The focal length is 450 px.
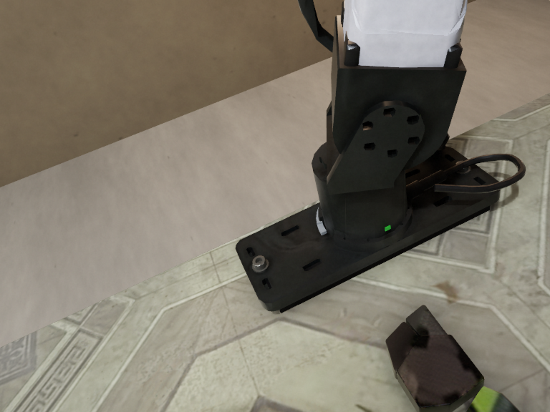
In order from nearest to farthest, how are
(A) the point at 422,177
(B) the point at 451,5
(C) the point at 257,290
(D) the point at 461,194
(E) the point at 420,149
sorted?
1. (B) the point at 451,5
2. (E) the point at 420,149
3. (C) the point at 257,290
4. (D) the point at 461,194
5. (A) the point at 422,177

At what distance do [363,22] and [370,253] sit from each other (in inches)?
6.38

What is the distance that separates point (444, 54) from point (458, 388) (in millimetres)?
174

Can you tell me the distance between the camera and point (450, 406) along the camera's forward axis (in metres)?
0.237

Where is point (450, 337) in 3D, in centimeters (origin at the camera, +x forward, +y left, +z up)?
(26.1, -10.2, -7.7)

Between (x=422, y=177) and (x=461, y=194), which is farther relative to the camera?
(x=422, y=177)

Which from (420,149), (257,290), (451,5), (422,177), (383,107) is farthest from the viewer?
(422,177)

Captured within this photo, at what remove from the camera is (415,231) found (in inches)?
12.60

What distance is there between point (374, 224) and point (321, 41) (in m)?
0.135

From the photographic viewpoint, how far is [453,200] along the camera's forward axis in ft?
1.091

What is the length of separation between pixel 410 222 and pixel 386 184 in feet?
0.238

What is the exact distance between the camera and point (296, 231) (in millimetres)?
347

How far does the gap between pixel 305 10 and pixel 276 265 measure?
0.580ft

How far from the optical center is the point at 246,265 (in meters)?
0.334

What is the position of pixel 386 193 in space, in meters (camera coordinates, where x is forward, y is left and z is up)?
(0.288, -0.072, 0.008)

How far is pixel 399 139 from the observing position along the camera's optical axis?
0.791 feet

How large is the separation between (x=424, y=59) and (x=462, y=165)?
0.148 meters

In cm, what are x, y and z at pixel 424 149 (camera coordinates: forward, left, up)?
(25.0, -8.4, 3.2)

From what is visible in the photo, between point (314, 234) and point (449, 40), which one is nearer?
point (449, 40)

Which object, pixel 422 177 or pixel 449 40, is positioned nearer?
pixel 449 40

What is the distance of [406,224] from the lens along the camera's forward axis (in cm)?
31.6

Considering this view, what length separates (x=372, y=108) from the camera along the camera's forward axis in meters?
0.232

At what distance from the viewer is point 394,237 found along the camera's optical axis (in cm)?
31.3
